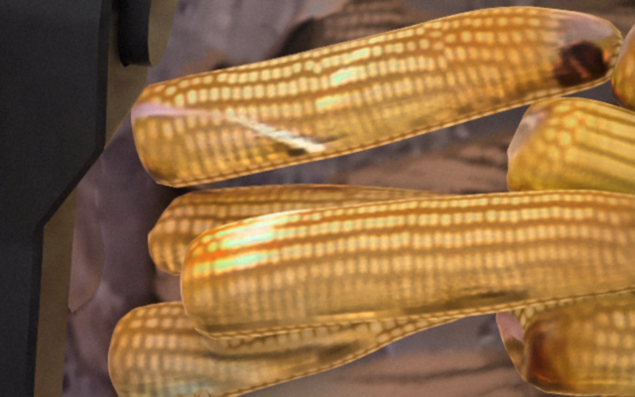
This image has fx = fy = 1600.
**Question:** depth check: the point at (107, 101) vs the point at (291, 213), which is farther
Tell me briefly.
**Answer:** The point at (291, 213) is further.

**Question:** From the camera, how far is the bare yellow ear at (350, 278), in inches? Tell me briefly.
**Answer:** It's about 26.8 inches away.

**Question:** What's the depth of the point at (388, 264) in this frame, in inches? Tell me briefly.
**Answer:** Close to 26.7 inches.

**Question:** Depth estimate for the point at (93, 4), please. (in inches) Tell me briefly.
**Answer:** The point at (93, 4) sits about 14.2 inches away.

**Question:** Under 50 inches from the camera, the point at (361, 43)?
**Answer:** yep

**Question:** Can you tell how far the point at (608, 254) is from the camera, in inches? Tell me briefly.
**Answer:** That's 26.1 inches.

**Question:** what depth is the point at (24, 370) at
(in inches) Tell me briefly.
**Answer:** Approximately 16.3 inches.

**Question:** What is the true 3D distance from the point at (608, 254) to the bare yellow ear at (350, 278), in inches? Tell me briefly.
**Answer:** About 4.3 inches, straight-line.

